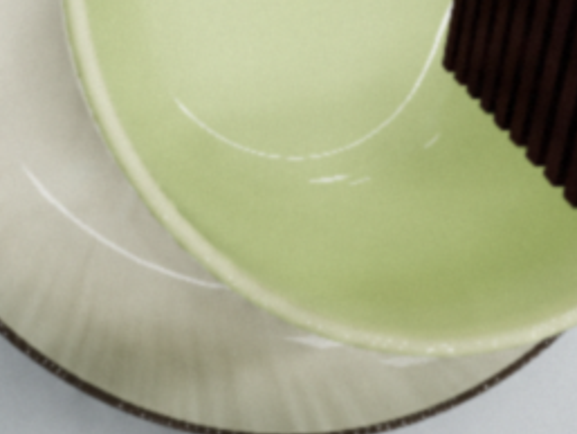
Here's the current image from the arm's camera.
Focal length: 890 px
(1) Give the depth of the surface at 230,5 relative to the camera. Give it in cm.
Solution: 18.6
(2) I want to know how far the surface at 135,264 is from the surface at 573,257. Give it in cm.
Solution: 8.3
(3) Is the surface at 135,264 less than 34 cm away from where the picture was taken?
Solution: yes
